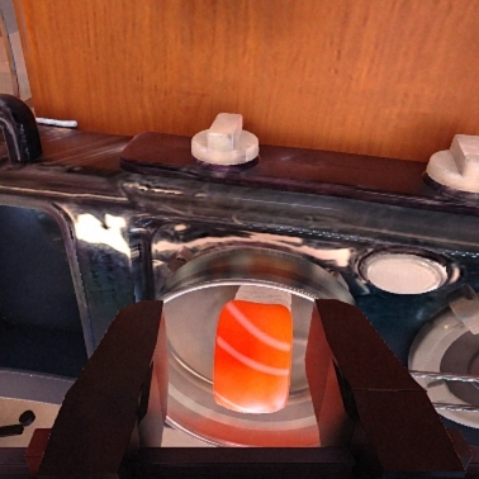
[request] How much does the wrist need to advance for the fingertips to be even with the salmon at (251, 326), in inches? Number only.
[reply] 1.1
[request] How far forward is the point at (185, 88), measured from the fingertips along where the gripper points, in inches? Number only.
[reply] 4.1
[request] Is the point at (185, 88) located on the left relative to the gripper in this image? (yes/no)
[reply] Yes
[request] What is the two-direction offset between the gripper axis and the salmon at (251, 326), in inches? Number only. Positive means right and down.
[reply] (0.3, 1.0)
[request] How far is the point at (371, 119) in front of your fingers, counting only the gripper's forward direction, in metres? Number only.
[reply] 0.091
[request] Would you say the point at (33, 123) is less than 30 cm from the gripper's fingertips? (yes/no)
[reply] Yes
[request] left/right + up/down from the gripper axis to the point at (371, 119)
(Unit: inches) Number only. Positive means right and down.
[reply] (2.3, -1.2)
